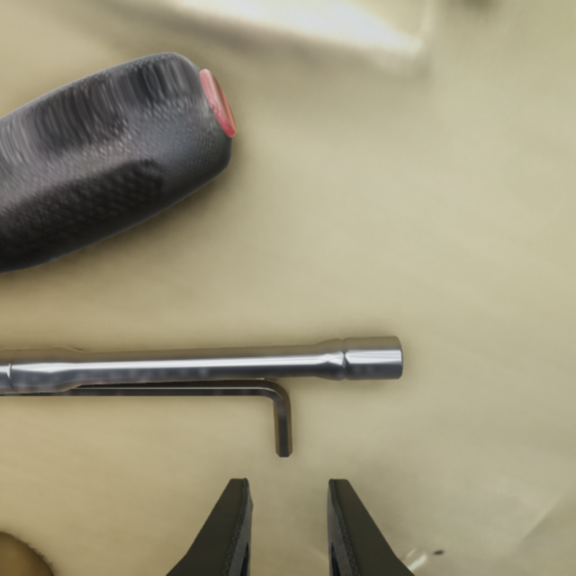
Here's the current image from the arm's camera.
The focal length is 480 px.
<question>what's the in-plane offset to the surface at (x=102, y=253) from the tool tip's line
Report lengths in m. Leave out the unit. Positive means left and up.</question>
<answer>0.050, 0.058</answer>
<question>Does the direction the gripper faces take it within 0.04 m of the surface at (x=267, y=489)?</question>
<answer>yes</answer>
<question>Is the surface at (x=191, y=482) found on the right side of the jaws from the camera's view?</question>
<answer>no</answer>
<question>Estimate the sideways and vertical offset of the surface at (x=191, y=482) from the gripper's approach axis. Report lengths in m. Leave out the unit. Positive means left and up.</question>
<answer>0.033, -0.024</answer>
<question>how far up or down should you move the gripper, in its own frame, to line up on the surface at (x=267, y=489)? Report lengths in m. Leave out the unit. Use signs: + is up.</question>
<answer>-0.027</answer>
